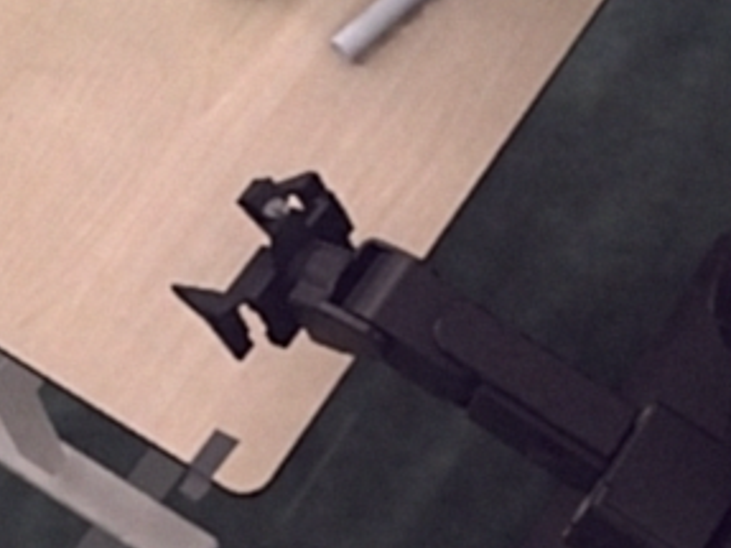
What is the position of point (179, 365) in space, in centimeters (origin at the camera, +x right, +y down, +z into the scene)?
(-15.5, 7.7, 153.5)

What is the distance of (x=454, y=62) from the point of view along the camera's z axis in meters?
1.660

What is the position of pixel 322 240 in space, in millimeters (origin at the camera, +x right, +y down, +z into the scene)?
(-33, -25, 1403)

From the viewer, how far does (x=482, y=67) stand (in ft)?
5.435

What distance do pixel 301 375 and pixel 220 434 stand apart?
84 millimetres

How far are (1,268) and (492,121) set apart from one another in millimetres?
448

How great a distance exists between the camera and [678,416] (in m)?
1.317

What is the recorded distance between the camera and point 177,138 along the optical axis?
1.636m

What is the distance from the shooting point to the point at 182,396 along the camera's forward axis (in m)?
1.522

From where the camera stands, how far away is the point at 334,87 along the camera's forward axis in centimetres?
165.3

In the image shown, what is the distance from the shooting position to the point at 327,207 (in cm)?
139.7

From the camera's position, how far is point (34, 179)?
1622 mm

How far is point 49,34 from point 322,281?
1.602 ft

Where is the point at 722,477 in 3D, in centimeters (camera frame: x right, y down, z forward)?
(23.9, 13.7, 129.0)

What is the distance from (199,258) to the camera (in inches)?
62.21
